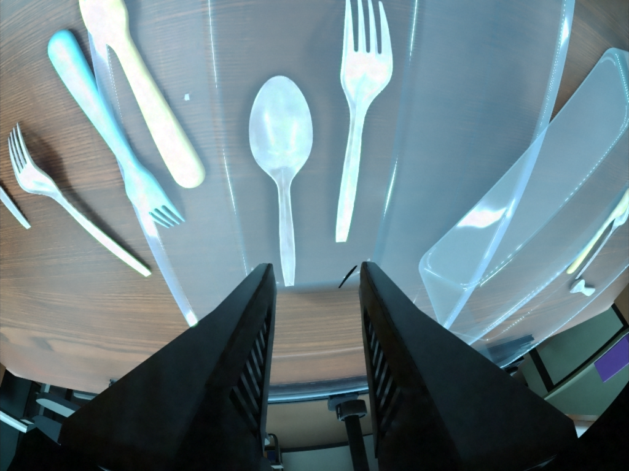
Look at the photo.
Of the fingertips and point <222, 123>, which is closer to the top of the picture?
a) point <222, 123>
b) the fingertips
a
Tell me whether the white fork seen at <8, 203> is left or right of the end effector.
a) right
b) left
b
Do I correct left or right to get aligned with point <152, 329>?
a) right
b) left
b
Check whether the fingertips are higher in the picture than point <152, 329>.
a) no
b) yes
b
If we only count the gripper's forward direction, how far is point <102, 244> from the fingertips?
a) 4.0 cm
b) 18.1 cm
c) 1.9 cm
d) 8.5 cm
d
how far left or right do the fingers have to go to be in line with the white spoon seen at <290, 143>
Left: 1.4 cm
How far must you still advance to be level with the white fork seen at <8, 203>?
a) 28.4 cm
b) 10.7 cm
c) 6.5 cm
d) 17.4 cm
c
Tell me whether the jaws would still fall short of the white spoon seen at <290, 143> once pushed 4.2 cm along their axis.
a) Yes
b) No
a
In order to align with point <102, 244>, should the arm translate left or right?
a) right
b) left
b
